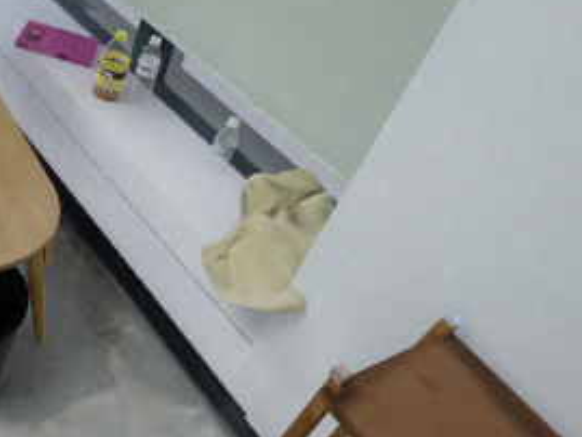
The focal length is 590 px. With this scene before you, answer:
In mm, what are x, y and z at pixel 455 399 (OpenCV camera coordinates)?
(214, 247, 886)

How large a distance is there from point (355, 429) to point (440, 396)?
0.162m

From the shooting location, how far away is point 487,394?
92.2 cm

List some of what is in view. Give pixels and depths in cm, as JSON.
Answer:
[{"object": "magenta rectangular block", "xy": [40, 33], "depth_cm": 177.5}, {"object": "crumpled beige cloth", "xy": [284, 200], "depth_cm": 136.9}, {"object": "leaf tea bottle", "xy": [113, 81], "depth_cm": 163.1}]

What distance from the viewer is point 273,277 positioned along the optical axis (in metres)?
1.263

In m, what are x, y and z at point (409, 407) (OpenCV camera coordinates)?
(0.147, 0.248, 0.836)

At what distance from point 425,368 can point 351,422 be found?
179 millimetres

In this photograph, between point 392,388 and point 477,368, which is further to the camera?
point 477,368

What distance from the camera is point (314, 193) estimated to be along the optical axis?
55.75 inches

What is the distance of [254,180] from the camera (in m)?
1.335

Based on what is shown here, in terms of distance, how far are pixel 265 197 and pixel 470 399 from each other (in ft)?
2.032

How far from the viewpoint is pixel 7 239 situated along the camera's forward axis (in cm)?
103.8

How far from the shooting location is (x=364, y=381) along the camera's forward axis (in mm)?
835

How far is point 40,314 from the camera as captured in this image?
131.6 cm

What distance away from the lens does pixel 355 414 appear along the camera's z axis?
2.581ft

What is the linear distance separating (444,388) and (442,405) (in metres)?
0.033
